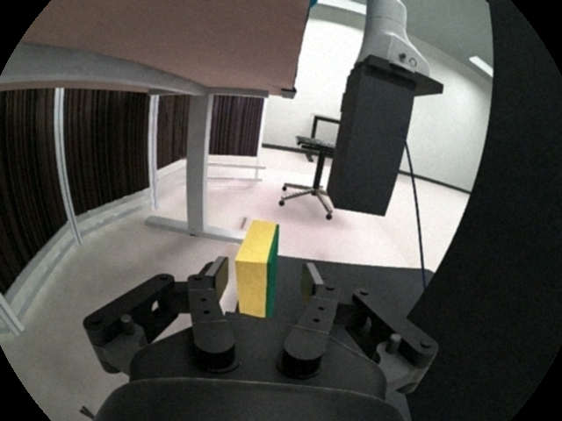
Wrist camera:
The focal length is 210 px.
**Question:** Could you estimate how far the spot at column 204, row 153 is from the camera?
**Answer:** 78.4 centimetres.

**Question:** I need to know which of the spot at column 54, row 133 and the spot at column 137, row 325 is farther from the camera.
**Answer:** The spot at column 54, row 133.

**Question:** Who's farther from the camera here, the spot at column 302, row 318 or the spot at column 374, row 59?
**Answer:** The spot at column 374, row 59.

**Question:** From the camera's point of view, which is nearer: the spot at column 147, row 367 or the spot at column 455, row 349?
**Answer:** The spot at column 147, row 367.

